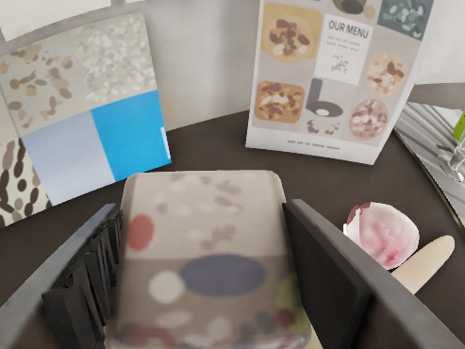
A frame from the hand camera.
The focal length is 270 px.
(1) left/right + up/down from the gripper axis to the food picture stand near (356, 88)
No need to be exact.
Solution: right: 5 inches, up: 3 inches
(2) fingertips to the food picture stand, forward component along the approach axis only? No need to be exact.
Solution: 5 inches
